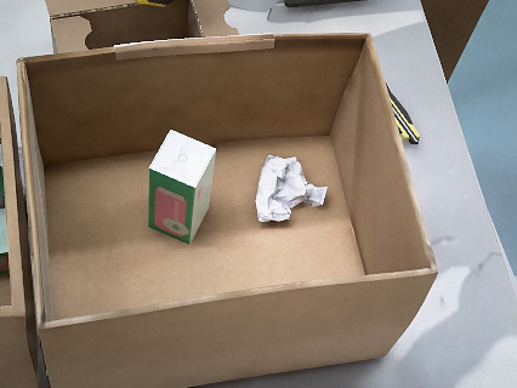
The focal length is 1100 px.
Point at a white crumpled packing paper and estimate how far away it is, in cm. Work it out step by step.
Pixel: (274, 189)
Opposite edges: (258, 187), (325, 194)
Apparent size = sqrt((325 - 258)^2 + (194 - 187)^2) = 67 px
Actual size ≈ 10.0 cm
Depth = focal length * actual size / apparent size = 1100 * 10.0 / 67 = 164.2 cm
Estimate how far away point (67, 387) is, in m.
1.396
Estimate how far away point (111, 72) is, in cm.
144.9
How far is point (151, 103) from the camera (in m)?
1.552
